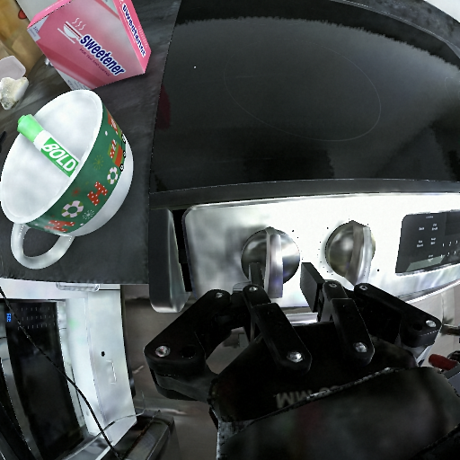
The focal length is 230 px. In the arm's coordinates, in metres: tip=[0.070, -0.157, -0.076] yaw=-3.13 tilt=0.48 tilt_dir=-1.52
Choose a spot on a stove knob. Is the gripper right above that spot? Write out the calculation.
Stove knob: at (341, 247)
Going straight down, the gripper lands at: (276, 275)
Error right in the image ≈ 0.057 m
Error up in the image ≈ 0.021 m
Image right, in the arm's axes = (cos(yaw), sin(yaw)) = (cos(-3.13), sin(-3.13)) = (-1.000, -0.012)
Image up, in the arm's axes = (-sin(yaw), cos(yaw)) = (0.012, -1.000)
Move = error right * image right + error up * image up = 0.057 * (-1.000, -0.012) + 0.021 * (0.012, -1.000) = (-0.057, -0.022) m
Goal = tip + move = (0.070, -0.157) + (-0.057, -0.022) = (0.013, -0.179) m
Distance to move = sqrt((-0.057)^2 + (-0.022)^2) = 0.061 m
Lined up (within 0.02 m)? 0.061 >= 0.02, so no
